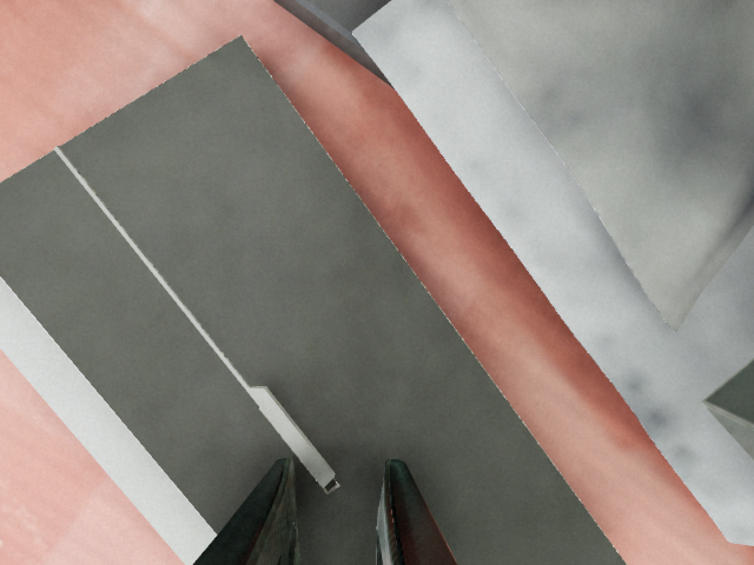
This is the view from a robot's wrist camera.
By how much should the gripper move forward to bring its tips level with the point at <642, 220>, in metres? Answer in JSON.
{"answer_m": 0.012}
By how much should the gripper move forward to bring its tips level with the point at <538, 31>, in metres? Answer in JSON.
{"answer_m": 0.018}
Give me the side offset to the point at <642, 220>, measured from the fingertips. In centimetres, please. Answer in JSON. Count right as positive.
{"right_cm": 5.9}
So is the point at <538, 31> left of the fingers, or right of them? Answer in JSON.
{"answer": "right"}
